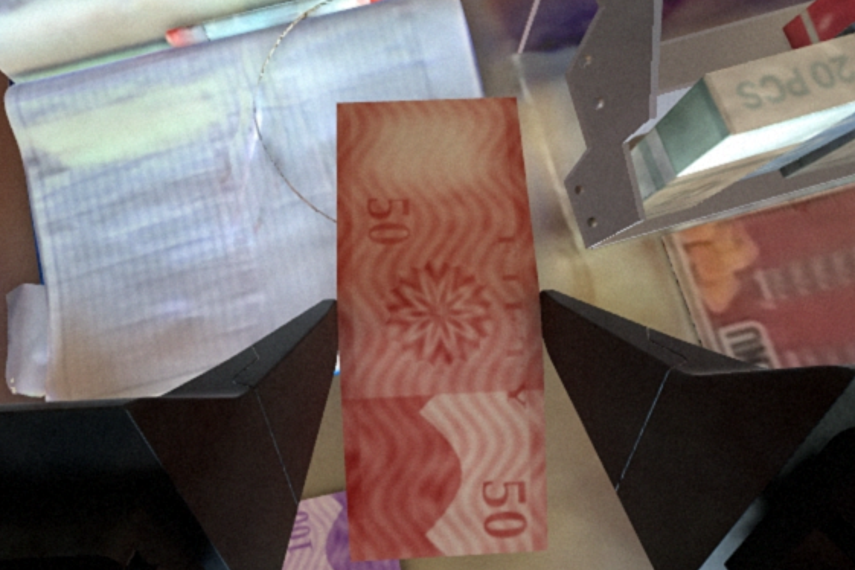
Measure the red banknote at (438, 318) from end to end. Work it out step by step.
Real size ≈ 15.6 cm
Edge pixels: (426, 100), (452, 555)
Apparent size = √((452 − 426)² + (555 − 100)²) = 456 px
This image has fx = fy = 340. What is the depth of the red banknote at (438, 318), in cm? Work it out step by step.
Depth = focal length × real size / apparent size = 340 × 15.6 / 456 = 11.6 cm
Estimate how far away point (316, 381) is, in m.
0.09
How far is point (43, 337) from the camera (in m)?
0.19
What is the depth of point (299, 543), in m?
0.18
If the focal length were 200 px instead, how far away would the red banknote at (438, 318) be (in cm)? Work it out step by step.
Depth = focal length × real size / apparent size = 200 × 15.6 / 456 = 6.8 cm
